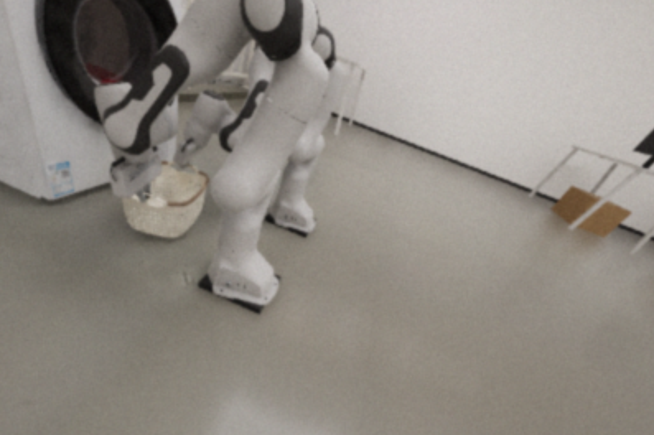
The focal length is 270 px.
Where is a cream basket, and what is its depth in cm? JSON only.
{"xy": [165, 208], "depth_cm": 84.6}
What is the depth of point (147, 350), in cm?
62.9
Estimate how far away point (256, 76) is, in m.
0.870
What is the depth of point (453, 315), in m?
1.088
